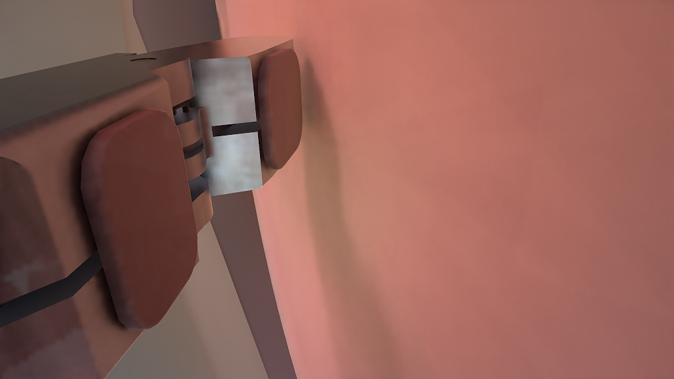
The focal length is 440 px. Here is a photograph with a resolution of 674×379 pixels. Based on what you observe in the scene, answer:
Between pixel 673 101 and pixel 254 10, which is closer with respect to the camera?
pixel 673 101

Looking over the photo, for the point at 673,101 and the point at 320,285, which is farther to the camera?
the point at 320,285

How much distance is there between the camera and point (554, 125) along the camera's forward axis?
4.9 cm

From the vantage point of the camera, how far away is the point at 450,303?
77mm

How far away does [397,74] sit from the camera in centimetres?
8.3

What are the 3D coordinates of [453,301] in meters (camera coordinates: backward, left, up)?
(-0.076, -0.020, -0.020)

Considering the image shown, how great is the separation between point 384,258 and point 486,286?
40 millimetres

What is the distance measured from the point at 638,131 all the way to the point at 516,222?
0.067 ft

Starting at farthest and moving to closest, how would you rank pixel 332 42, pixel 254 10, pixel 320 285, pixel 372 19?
pixel 254 10
pixel 320 285
pixel 332 42
pixel 372 19

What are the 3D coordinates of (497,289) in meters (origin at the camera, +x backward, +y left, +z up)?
(-0.063, -0.023, -0.015)

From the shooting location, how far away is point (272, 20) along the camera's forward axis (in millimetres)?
184

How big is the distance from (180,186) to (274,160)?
44 mm

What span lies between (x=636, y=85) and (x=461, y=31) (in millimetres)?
28

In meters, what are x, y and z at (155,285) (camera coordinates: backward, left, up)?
(-0.063, 0.026, -0.014)

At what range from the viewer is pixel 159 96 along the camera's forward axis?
0.221 feet

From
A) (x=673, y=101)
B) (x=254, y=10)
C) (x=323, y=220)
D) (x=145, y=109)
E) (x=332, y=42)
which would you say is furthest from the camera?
(x=254, y=10)

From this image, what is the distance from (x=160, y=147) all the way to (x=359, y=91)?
0.053 metres

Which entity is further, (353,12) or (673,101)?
(353,12)

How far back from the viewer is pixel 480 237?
6.6 centimetres

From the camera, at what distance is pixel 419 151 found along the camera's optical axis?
0.079 meters

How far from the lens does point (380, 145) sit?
9.6cm

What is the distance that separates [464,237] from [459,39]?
0.030 metres

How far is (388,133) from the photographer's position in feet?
0.298
